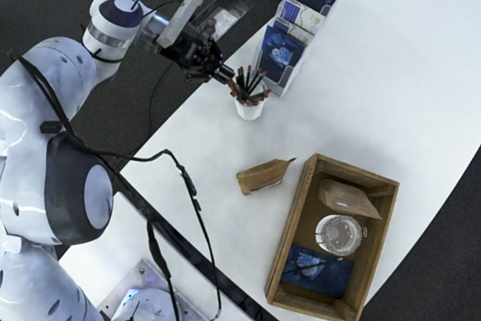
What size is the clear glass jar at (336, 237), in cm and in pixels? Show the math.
Physical size ≈ 9.6 cm
Edge pixels: (327, 250), (351, 217)
Apparent size = √((351 − 327)² + (250 − 217)²) = 41 px
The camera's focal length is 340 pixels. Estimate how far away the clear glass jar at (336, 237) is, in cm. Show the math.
Distance from the camera = focal length × physical size ÷ apparent size = 340 × 9.6 ÷ 41 = 79.6 cm
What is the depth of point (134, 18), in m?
0.551
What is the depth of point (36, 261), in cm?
28.5
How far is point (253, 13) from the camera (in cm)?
172.0
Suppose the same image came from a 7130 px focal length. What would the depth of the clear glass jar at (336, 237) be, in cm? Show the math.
Distance from the camera = focal length × physical size ÷ apparent size = 7130 × 9.6 ÷ 41 = 1669.5 cm
